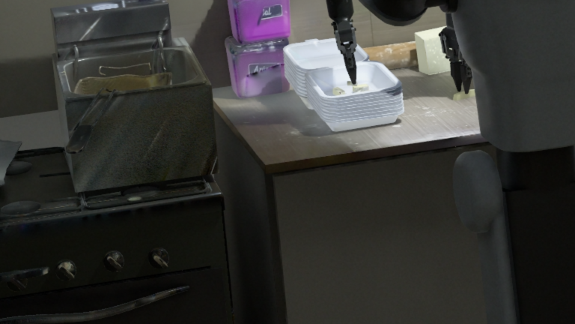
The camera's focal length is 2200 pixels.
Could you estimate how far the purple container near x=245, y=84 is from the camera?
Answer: I'd estimate 14.6 feet.
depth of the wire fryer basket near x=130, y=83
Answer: 14.0 feet or so.
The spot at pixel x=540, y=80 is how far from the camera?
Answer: That's 12.1 feet.
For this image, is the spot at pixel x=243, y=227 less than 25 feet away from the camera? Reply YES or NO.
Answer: YES
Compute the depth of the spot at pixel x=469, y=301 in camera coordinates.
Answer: The spot at pixel x=469, y=301 sits about 13.7 feet away.
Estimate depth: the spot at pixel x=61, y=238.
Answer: About 13.0 feet.
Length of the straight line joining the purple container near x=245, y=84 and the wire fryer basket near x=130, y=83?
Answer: I'd say 1.0 feet.
